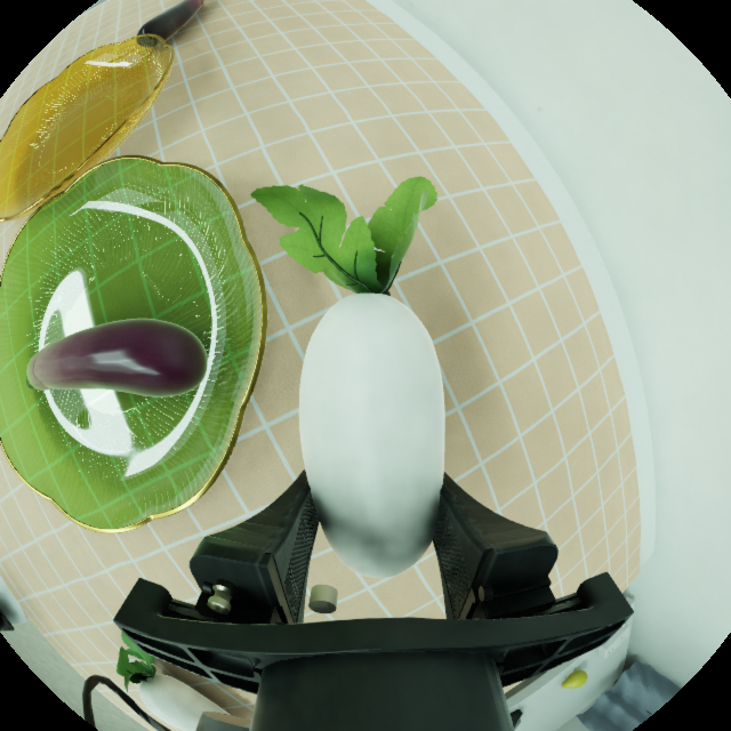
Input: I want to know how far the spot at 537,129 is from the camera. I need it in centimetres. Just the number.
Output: 23.9
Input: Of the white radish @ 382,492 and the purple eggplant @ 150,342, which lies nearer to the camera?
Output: white radish
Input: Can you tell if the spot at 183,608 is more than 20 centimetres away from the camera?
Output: No
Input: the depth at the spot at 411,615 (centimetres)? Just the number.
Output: 20.0
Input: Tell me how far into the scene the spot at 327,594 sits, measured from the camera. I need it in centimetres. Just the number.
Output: 5.3
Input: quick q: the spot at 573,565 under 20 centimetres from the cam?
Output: No
